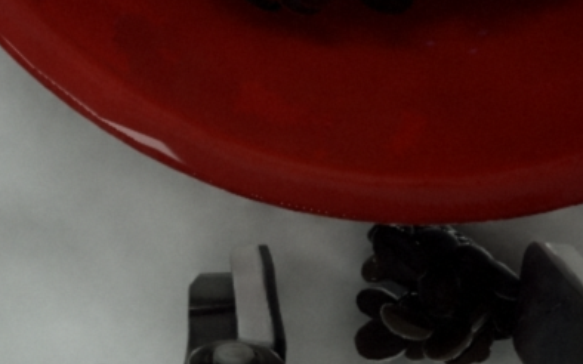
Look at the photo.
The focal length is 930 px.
Q1. From this vantage point, how far off is point [517, 210]? (in mm)
A1. about 132 millimeters

Q2. Where along the depth axis is point [474, 354], counting from the camera? (in mm)
A2. about 177 millimeters

Q3. how far is point [517, 210] from point [104, 181] in real life
(in mm)
A3. about 85 millimeters

Q4. Using depth, how far is point [486, 105] from point [187, 62]? (in mm)
A4. about 49 millimeters

Q5. Which is nearer to us in this shot, point [187, 62] or point [261, 150]?
A5. point [261, 150]

Q6. please estimate depth for point [486, 105]
(in mm)
A6. about 157 millimeters

Q7. From where this photo was taken, how far away is point [104, 181]? (in mm)
A7. about 183 millimeters

